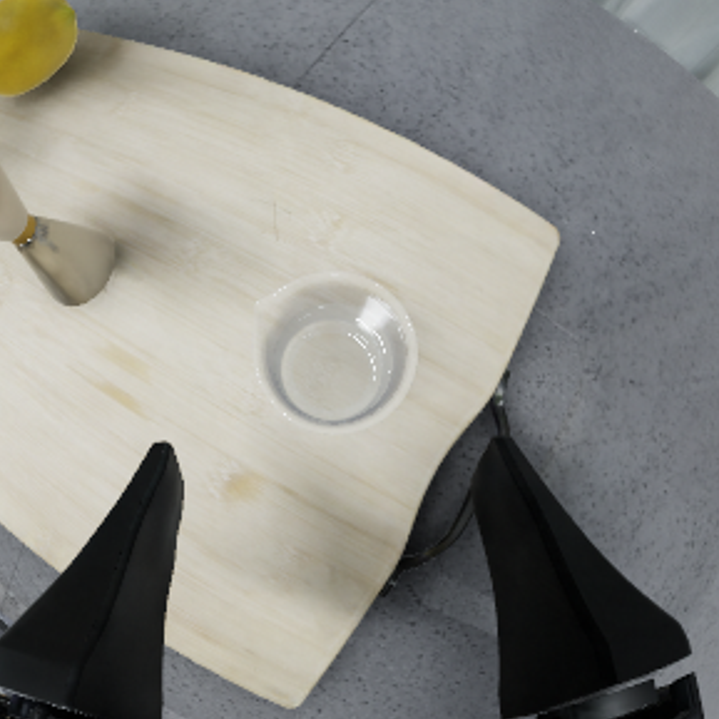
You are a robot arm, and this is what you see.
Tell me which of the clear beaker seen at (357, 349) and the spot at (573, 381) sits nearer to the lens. the clear beaker seen at (357, 349)
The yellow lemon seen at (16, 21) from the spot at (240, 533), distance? 29.3 centimetres
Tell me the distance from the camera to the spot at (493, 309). 20.0 centimetres
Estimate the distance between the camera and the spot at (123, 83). 20.0 centimetres
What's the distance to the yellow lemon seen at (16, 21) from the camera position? 14.0 centimetres
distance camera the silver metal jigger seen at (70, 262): 16.0 centimetres
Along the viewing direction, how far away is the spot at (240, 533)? 17.7 centimetres
